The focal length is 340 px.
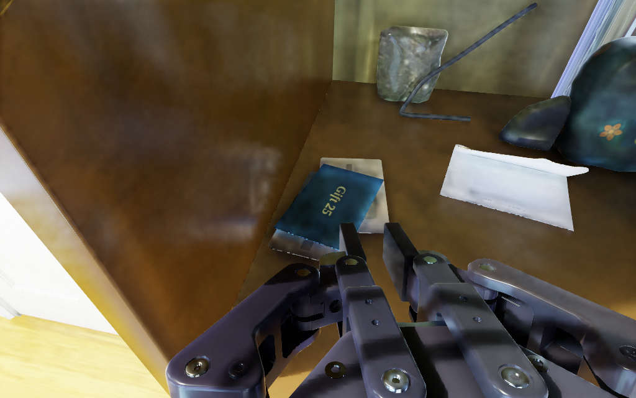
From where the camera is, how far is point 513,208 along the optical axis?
0.253 m

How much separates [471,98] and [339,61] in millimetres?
164

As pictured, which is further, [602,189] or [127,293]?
[602,189]

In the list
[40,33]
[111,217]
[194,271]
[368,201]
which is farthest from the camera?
[368,201]

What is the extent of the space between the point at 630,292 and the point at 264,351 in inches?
8.84

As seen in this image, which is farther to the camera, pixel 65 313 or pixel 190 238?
pixel 65 313

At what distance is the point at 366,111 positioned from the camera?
369 mm

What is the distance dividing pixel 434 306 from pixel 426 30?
317 mm

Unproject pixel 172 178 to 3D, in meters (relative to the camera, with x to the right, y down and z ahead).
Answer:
(-0.051, -0.007, 0.119)

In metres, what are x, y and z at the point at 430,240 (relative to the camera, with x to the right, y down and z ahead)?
(0.078, 0.029, 0.231)

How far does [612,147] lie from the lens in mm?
272

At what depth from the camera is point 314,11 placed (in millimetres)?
288

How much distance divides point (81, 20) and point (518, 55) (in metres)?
0.422

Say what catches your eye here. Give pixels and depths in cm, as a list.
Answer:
- cards (316, 208): 24.3 cm
- small dark wedge (537, 132): 29.9 cm
- card (294, 247): 21.9 cm
- folded white paper (483, 171): 28.6 cm

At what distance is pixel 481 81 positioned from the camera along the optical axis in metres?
0.397

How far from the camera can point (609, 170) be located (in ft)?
0.954

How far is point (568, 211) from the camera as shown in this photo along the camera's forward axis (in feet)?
0.820

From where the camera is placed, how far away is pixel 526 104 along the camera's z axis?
382mm
